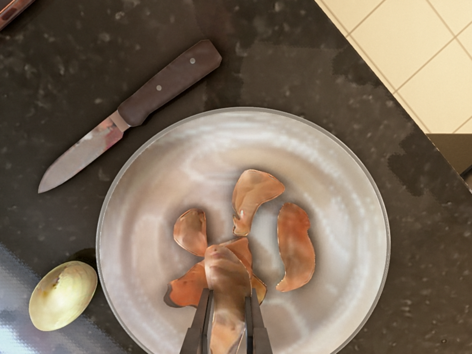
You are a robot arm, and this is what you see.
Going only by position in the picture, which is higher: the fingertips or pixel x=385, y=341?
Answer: In the picture, the fingertips appear higher than pixel x=385, y=341.
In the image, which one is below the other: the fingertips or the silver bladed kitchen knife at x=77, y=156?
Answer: The fingertips appear below the silver bladed kitchen knife at x=77, y=156 in the image.
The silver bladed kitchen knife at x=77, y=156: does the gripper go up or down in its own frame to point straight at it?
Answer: The gripper should go up.
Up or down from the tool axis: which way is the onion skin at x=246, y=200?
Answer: The gripper should go up.
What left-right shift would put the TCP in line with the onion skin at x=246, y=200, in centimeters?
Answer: 1.3cm to the right, approximately.
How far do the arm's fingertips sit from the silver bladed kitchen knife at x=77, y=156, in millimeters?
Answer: Estimated at 163mm.
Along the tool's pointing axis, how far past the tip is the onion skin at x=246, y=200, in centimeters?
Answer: About 4.1cm, forward only.
